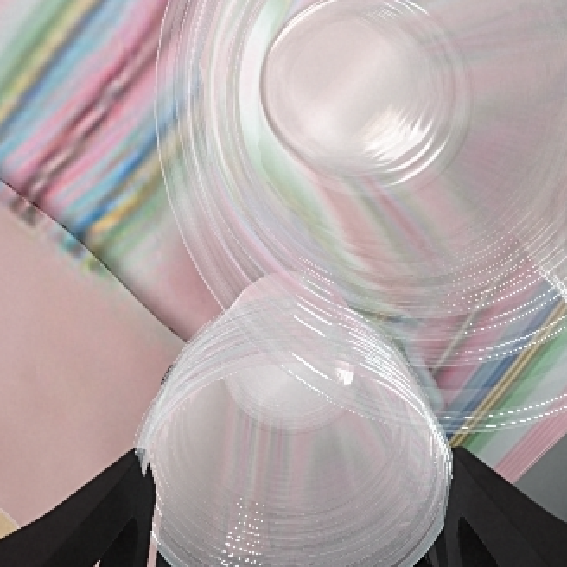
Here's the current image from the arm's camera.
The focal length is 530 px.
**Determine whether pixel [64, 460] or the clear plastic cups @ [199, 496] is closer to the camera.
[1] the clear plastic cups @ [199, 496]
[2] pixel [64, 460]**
[1]

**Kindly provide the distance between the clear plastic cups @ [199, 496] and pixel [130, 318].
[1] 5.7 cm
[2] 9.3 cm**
[2]

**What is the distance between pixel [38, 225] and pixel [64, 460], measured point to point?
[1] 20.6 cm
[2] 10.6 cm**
[2]

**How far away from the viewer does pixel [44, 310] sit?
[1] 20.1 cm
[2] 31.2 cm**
[1]

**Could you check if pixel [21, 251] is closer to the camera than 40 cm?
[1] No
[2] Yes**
[2]

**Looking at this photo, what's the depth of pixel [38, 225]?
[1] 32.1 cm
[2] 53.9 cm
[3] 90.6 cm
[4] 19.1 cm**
[4]

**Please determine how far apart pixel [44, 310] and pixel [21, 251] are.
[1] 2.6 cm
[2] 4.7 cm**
[1]

